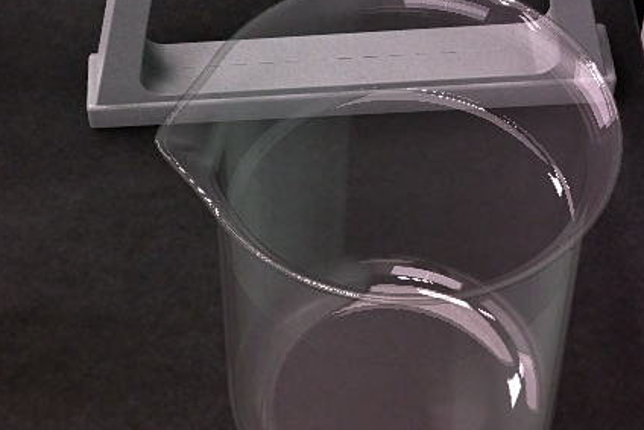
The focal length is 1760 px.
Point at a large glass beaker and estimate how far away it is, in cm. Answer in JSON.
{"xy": [476, 170], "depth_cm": 41.8}
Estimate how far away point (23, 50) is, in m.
0.565
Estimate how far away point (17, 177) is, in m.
0.532
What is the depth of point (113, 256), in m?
0.511
